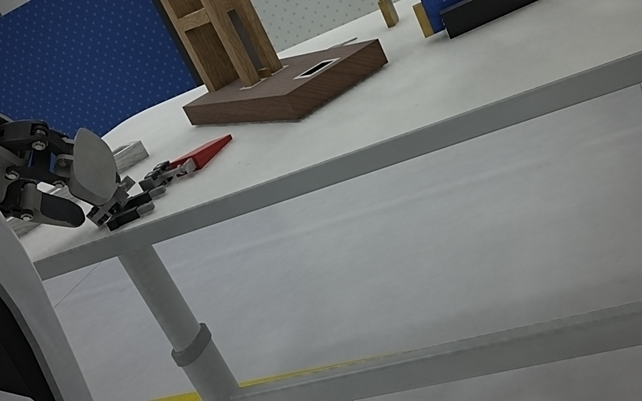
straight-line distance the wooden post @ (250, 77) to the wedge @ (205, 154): 136mm.
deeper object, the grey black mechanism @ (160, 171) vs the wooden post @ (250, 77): The wooden post.
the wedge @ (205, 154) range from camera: 663mm.
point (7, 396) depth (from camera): 250mm.
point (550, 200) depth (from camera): 1692mm.
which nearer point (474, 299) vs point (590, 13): Point (590, 13).
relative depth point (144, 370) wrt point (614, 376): 740mm.
